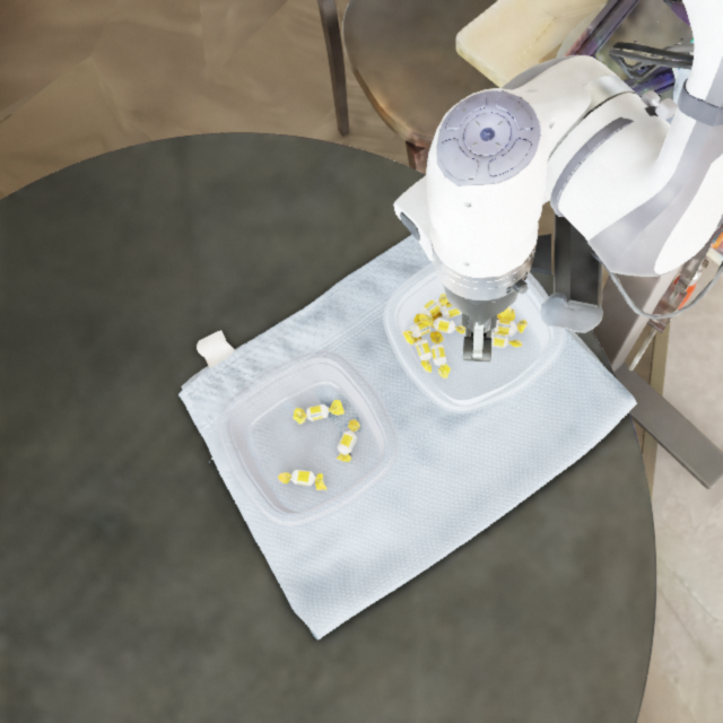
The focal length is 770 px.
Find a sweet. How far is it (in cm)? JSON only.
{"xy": [338, 410], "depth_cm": 88.2}
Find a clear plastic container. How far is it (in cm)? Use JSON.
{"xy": [258, 462], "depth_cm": 87.9}
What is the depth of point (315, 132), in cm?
194.7
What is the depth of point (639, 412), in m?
1.586
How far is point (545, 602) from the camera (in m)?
0.802
